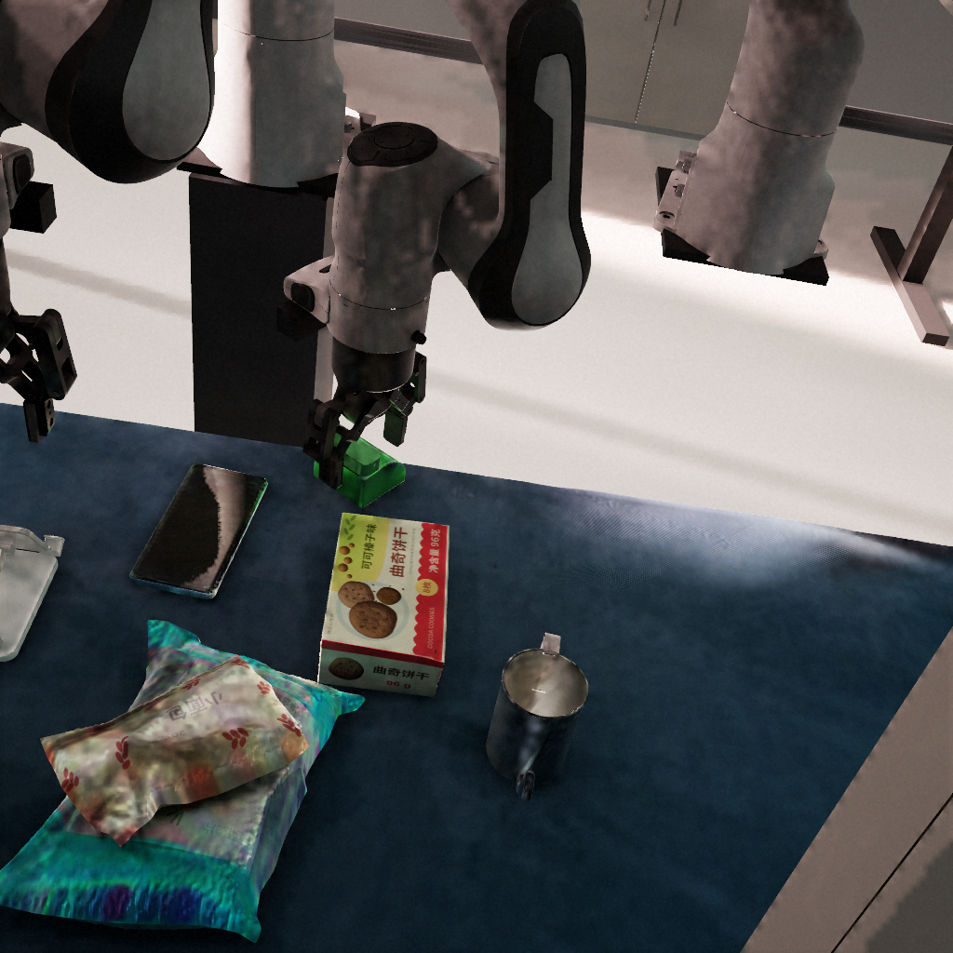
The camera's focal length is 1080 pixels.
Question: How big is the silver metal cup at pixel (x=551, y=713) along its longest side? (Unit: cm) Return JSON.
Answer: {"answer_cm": 11.1}

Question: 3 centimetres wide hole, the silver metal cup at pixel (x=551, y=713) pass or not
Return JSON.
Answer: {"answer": false}

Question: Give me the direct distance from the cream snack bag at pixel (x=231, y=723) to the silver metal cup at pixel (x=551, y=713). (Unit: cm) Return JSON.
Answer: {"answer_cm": 26.4}

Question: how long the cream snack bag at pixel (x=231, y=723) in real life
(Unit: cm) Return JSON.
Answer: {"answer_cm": 14.4}

